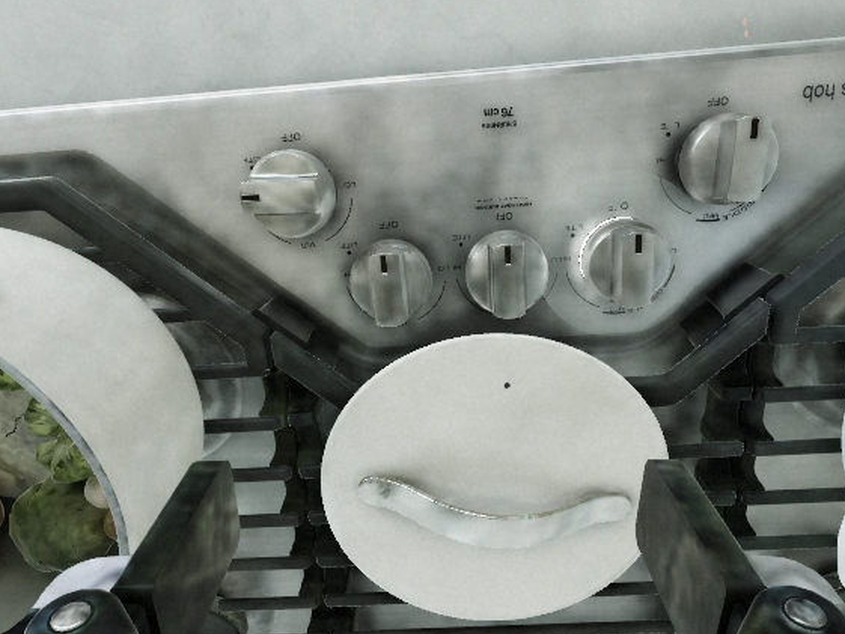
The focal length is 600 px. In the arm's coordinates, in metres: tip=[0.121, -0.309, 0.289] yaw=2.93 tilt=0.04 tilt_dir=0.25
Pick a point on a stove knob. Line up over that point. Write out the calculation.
Stove knob: at (616, 271)
Spot straight below the gripper: (445, 242)
Error right in the image ≈ 0.087 m
Error up in the image ≈ -0.006 m
Image right, in the arm's axes = (cos(yaw), sin(yaw)) = (cos(2.93), sin(2.93)) = (-0.978, 0.210)
Image up, in the arm's axes = (-sin(yaw), cos(yaw)) = (-0.210, -0.978)
Move = error right × image right + error up × image up = 0.087 × (-0.978, 0.210) + (-0.006) × (-0.210, -0.978) = (-0.084, 0.024) m
Target = tip + move = (0.121, -0.309) + (-0.084, 0.024) = (0.037, -0.285) m
Distance to move = √((-0.084)² + 0.024²) = 0.087 m
Lined up to begin with (within 0.02 m)? 0.087 ≥ 0.02, so no
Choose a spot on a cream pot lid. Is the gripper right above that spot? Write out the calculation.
Cream pot lid: at (433, 470)
Spot straight below the gripper: (445, 242)
Error right in the image ≈ -0.006 m
Error up in the image ≈ -0.120 m
Image right, in the arm's axes = (cos(yaw), sin(yaw)) = (cos(2.93), sin(2.93)) = (-0.978, 0.210)
Image up, in the arm's axes = (-sin(yaw), cos(yaw)) = (-0.210, -0.978)
Move = error right × image right + error up × image up = -0.006 × (-0.978, 0.210) + (-0.120) × (-0.210, -0.978) = (0.031, 0.116) m
Target = tip + move = (0.121, -0.309) + (0.031, 0.116) = (0.152, -0.193) m
Distance to move = √(0.031² + 0.116²) = 0.120 m
Lined up (within 0.02 m)? 0.120 ≥ 0.02, so no
